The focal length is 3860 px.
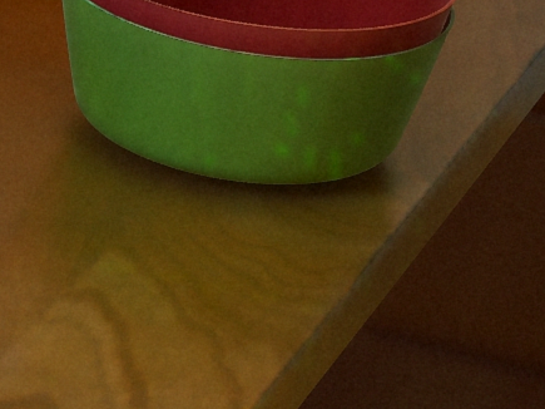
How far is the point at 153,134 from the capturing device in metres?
1.12

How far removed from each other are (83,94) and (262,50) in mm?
69

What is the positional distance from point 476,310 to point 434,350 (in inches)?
0.98

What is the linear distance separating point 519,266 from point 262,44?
48.5 centimetres

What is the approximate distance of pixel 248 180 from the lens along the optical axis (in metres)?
1.12

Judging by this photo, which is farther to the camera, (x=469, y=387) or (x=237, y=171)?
(x=469, y=387)

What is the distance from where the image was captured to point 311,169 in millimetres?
1120

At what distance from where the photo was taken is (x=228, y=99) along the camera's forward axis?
3.612 ft

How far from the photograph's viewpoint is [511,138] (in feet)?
5.07

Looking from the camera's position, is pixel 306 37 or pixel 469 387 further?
pixel 469 387

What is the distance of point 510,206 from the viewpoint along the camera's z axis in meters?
1.55

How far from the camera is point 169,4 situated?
119.6 cm

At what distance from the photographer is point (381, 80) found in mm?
1112

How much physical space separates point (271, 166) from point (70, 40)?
0.238ft

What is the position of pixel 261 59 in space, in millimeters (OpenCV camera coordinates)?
(-3, -41, 1093)

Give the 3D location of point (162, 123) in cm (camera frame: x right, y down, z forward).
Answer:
(-3.2, -2.3, 111.3)

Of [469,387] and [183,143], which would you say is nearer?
[183,143]
